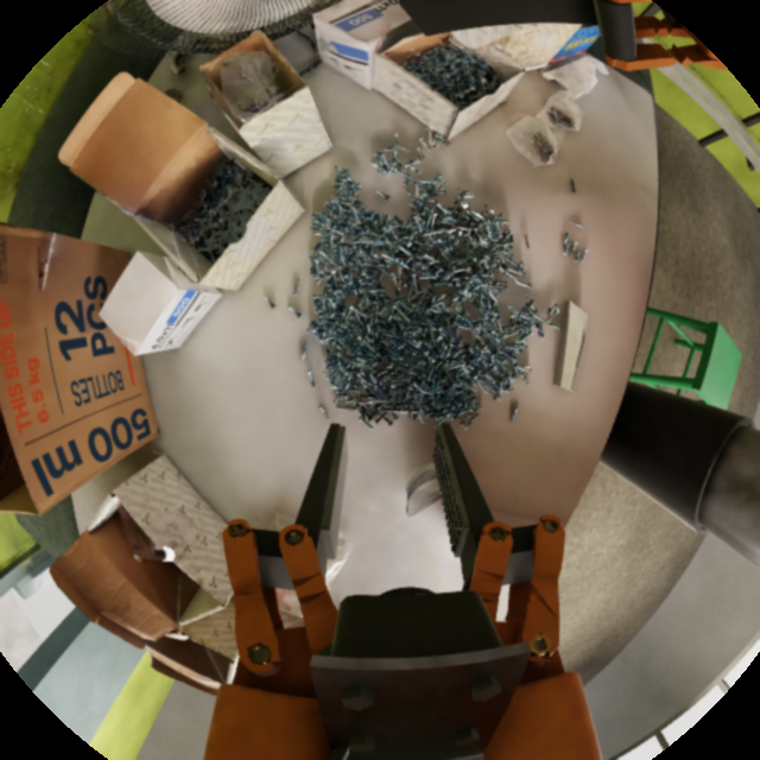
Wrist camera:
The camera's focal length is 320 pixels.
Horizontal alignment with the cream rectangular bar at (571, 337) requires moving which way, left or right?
right
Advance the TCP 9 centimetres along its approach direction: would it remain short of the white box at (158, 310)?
yep
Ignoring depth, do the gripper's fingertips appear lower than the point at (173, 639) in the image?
nope
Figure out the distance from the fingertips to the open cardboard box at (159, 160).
about 35.4 centimetres
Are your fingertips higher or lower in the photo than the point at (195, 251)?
lower
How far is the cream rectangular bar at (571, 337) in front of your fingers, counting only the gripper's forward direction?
about 19.2 centimetres
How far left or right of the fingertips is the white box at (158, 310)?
left by 22.5 centimetres
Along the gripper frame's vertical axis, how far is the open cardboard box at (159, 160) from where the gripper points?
up by 20.6 centimetres
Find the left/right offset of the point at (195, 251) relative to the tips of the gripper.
left by 22.4 centimetres
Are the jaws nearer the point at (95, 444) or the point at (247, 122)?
the point at (247, 122)
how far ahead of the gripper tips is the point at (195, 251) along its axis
about 22.1 centimetres
